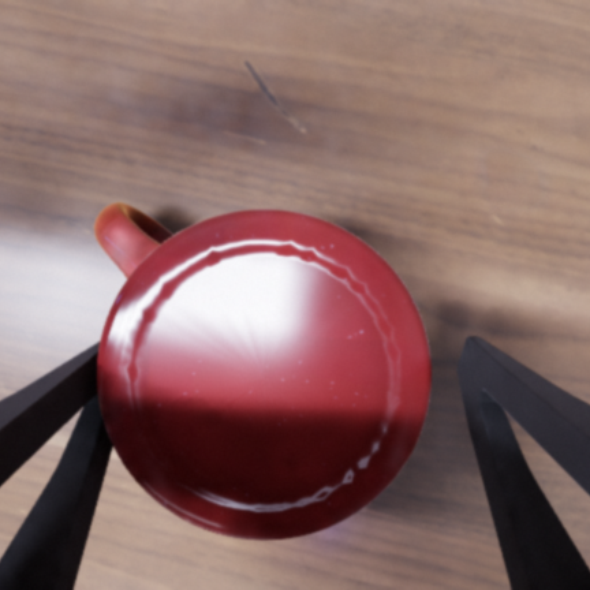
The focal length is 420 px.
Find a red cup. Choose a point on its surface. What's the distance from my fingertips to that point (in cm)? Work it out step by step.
Where the fingertips would meet: at (293, 352), depth ≈ 11.9 cm
Red cup: at (313, 385), depth ≈ 10.1 cm
Forward = object depth - fingertip depth = 10.1 - 11.9 = -1.8 cm
Right of the fingertips ≈ 0.5 cm
Down from the fingertips ≈ 0.6 cm
Straight-line distance = √(forward² + right² + down²) = √((-1.8)² + 0.5² + 0.6²) = 2.0 cm
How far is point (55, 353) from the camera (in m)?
0.178
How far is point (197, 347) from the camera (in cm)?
10.0
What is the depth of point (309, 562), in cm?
18.4
